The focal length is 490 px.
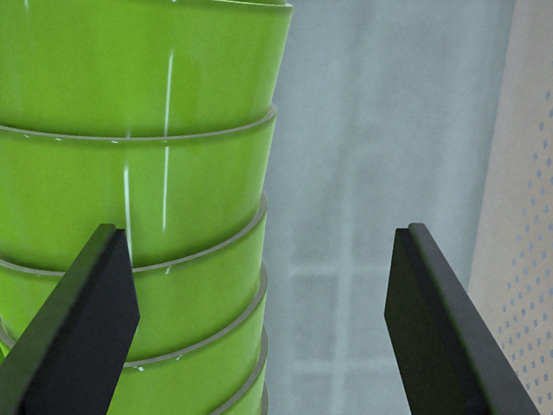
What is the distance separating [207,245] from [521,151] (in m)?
0.157

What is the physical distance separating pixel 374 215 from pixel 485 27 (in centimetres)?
10.3

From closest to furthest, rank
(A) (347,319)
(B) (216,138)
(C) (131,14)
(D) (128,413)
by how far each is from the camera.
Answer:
(C) (131,14)
(B) (216,138)
(D) (128,413)
(A) (347,319)

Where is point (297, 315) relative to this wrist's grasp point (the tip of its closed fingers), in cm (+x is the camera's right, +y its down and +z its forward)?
(1.5, 4.5, 15.8)

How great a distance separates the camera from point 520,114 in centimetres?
22.8

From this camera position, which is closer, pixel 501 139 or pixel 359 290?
pixel 501 139

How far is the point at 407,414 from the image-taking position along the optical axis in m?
0.319

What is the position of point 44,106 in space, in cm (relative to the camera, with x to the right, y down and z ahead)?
(-6.1, -2.6, 12.9)

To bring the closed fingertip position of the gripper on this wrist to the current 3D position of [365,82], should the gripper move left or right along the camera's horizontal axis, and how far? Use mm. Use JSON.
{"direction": "right", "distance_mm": 46}

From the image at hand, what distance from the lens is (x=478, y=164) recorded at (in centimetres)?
25.2

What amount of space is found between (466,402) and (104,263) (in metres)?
0.075

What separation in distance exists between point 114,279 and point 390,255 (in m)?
0.188

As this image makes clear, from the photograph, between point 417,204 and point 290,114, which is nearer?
point 290,114

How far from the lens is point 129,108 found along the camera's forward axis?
0.130 m

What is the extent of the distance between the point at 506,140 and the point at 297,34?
0.113m

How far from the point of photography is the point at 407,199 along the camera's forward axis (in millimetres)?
259

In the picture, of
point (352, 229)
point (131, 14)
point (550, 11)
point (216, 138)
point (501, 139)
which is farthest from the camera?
point (352, 229)

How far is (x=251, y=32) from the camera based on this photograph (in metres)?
0.138

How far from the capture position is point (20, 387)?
0.251ft

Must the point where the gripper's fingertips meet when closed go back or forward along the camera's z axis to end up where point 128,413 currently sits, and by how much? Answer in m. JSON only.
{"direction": "forward", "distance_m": 0.041}

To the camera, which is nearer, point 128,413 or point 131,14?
point 131,14

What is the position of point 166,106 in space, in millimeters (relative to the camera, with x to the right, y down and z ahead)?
(-30, -27, 133)

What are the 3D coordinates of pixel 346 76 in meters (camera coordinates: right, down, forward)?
(0.033, -0.062, 0.232)

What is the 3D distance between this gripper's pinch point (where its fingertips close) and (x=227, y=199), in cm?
3.9

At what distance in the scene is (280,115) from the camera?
23.8 cm

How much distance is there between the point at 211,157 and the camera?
0.144 metres
